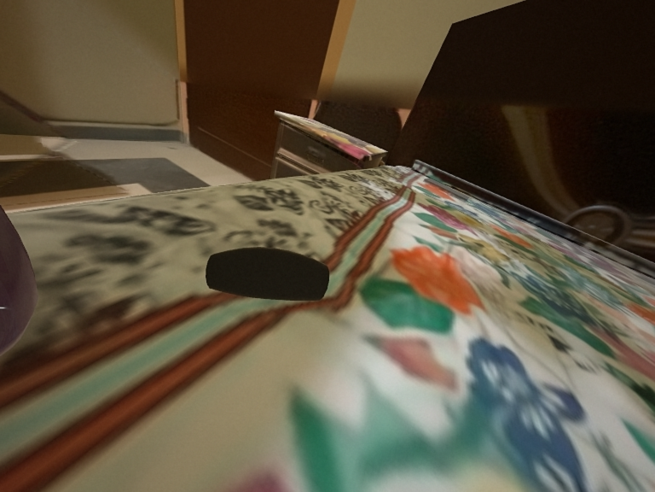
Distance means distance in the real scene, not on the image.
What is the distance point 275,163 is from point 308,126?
22.6cm

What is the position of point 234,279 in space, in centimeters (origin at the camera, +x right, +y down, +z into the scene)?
(-4.9, 1.8, 10.7)

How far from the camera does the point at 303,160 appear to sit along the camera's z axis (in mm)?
824

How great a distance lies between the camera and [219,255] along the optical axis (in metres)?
0.112

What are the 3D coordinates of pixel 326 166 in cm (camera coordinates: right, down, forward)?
(-0.5, -31.0, 79.1)

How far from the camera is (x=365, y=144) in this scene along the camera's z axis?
0.815 metres

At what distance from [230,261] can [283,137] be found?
852mm

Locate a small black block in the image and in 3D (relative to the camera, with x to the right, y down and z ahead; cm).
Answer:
[292,278], at (-2.0, 1.8, 11.3)

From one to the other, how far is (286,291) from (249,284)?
2.0 centimetres

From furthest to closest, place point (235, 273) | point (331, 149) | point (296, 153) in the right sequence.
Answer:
point (296, 153), point (331, 149), point (235, 273)

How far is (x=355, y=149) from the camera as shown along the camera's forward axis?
28.01 inches

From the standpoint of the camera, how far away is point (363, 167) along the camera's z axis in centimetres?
75.2

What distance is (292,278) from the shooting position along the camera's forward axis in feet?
0.373

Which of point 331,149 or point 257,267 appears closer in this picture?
point 257,267

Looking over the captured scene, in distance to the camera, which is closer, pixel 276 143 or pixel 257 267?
pixel 257 267

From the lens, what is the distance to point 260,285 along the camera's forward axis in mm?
109

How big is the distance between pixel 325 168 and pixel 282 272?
2.477ft

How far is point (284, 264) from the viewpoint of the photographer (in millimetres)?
114
